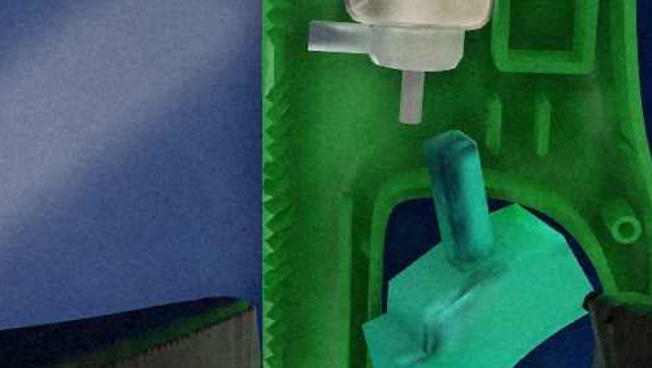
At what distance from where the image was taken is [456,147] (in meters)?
0.10

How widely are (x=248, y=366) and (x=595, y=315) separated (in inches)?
1.16

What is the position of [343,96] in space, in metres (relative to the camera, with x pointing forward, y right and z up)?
(0.110, 0.002, 0.009)

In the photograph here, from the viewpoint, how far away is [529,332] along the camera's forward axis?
106mm

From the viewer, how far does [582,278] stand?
106mm

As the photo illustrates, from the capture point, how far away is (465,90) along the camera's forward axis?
0.11m

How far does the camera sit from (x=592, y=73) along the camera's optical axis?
10.7 cm

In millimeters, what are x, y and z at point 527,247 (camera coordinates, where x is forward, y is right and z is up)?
(102, 20, -6)

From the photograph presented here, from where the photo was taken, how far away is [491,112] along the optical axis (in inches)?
4.15

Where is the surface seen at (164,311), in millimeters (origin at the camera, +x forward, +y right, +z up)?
(74, -11, -9)

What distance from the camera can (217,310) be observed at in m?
0.08

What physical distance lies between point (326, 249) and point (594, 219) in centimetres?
2.9

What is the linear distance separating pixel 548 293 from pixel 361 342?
23 millimetres

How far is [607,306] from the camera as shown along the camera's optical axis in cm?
8.6

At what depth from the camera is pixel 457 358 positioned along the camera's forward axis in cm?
10.3

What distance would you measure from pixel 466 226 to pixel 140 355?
53mm
